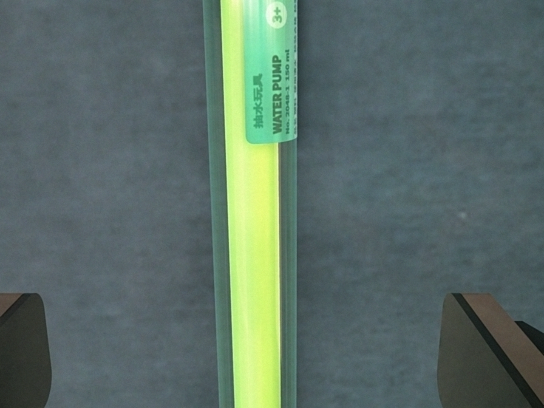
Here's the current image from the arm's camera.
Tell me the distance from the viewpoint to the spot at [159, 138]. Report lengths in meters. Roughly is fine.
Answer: 0.21 m.
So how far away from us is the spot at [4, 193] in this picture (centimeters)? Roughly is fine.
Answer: 21 cm.
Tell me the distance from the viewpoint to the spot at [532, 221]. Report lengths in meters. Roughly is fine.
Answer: 0.21 m.
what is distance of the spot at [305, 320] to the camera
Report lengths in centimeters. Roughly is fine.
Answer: 22 cm.
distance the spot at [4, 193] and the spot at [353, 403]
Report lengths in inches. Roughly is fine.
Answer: 6 in.
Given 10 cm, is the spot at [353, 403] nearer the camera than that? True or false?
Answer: False.
